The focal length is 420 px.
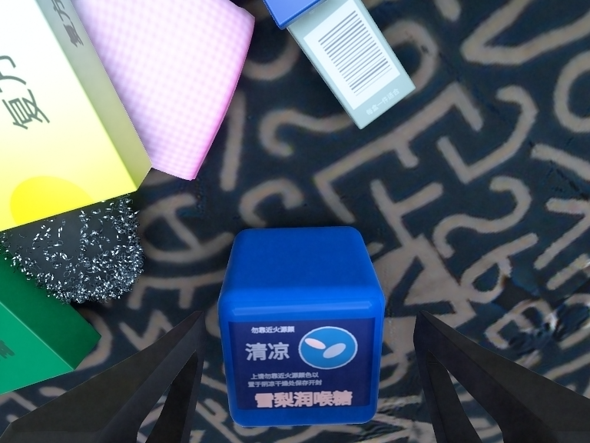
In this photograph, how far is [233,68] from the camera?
13.3 cm

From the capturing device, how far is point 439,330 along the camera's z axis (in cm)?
13.0

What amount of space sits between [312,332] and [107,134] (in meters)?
0.080

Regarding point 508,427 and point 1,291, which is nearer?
point 508,427

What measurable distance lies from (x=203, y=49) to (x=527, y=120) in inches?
4.81

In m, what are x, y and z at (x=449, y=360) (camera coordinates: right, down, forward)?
(0.045, 0.040, 0.122)

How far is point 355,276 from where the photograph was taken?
134mm

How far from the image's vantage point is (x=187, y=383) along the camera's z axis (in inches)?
5.37

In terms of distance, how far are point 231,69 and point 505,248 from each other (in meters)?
0.136

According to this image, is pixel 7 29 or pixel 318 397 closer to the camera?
pixel 7 29

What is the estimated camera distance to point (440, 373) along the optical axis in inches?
5.45

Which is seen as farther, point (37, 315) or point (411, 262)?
point (411, 262)

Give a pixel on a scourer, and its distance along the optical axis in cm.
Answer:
(48, 249), 14.9 cm

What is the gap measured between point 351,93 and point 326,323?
7.2 centimetres

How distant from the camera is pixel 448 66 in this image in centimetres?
15.2

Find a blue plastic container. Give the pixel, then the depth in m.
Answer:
(296, 325), 0.128 m

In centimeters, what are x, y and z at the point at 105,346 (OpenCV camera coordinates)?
(-9.1, 6.0, 20.1)

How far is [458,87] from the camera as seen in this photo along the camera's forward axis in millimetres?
155

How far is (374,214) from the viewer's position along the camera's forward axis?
0.175 m

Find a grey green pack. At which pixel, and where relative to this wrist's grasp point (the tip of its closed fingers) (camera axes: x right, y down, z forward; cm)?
(344, 26), offset (0.9, -9.6, -3.0)
